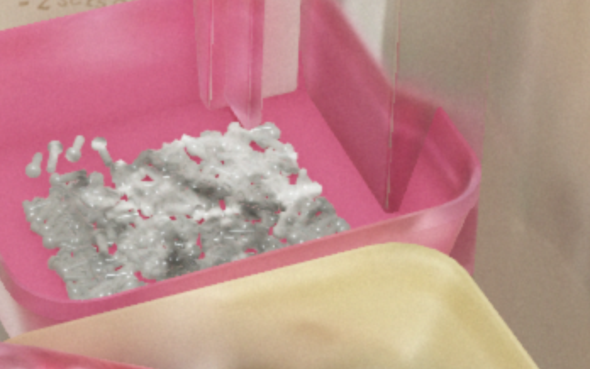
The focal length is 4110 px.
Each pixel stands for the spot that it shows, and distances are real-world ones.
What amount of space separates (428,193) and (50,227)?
0.473 feet

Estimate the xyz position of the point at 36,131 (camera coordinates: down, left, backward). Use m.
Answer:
(-0.021, 0.101, -1.602)

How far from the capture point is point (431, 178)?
1.558 meters

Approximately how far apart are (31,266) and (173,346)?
0.326 feet

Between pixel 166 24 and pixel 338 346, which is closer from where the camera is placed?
pixel 338 346

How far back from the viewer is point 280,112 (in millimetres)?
1625

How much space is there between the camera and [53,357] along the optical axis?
4.535ft

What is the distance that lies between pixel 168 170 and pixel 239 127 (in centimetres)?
3.8

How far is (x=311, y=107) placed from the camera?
5.344 feet

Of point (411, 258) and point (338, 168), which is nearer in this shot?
point (411, 258)

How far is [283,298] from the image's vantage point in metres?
1.477

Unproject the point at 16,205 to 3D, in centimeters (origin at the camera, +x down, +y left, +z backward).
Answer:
(0.8, 10.7, -157.0)

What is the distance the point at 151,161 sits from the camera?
1588 mm

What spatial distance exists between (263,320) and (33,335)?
8.9cm

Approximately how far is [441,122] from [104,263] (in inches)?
5.45

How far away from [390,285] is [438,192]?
0.073 metres

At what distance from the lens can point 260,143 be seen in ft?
5.256

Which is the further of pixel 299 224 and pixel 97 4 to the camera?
pixel 97 4

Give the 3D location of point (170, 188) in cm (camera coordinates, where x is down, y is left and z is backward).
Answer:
(0.2, 4.8, -157.4)

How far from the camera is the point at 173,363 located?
4.811 ft

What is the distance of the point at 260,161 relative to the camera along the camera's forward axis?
159.0cm
